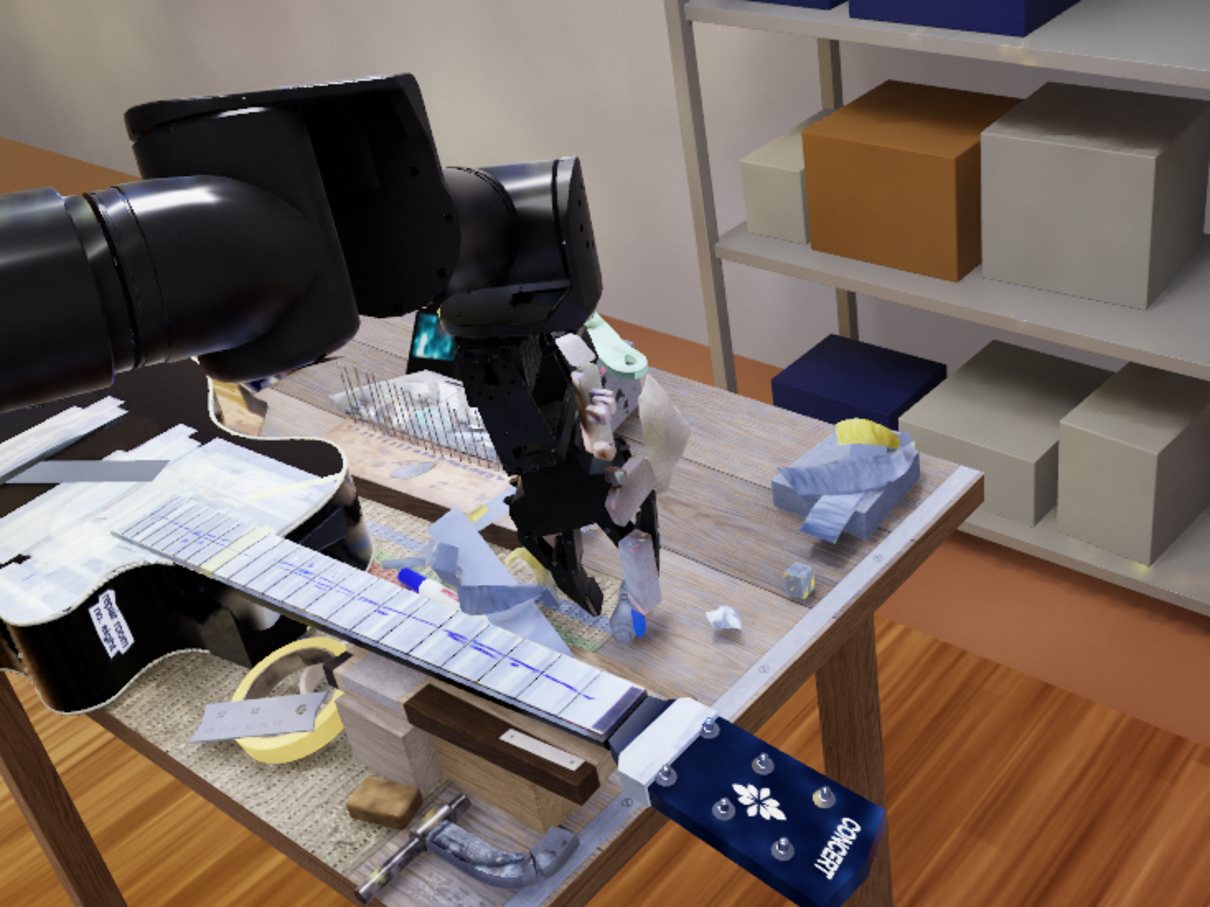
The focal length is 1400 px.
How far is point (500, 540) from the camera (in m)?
1.167
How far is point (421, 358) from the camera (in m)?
1.420
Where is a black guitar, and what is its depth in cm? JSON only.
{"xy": [272, 559], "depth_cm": 101.2}
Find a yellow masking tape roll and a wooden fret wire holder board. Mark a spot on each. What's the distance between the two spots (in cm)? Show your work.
Yellow masking tape roll: at (315, 653), depth ≈ 103.0 cm
Wooden fret wire holder board: at (427, 497), depth ≈ 120.3 cm
Offset across the image ≈ 11.7 cm
Depth offset = 120.3 - 103.0 = 17.3 cm
Distance = √(offset across the image² + depth offset²) = √(11.7² + 17.3²) = 20.9 cm
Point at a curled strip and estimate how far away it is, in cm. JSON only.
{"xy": [879, 474], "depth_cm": 114.2}
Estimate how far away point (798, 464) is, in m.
1.184
